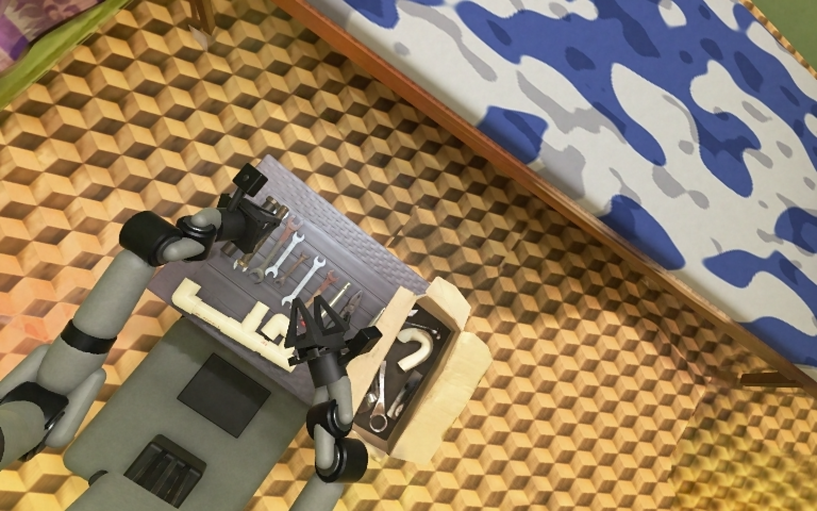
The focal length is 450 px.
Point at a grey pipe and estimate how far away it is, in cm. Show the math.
Pixel: (396, 407)
Opposite edges: (390, 417), (418, 372)
Size in pixels = sqrt((418 - 390)^2 + (417 - 372)^2) = 53 px
Real size: about 11.9 cm
Distance from the camera = focal length * real size / size in pixels = 450 * 11.9 / 53 = 101.0 cm
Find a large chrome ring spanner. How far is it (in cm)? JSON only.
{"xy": [377, 409], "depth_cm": 105.2}
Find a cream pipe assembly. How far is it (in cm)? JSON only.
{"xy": [253, 339], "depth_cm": 104.9}
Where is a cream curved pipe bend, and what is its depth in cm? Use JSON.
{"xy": [424, 339], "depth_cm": 107.8}
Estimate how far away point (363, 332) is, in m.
0.681
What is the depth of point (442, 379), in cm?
97.3
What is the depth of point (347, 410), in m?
0.680
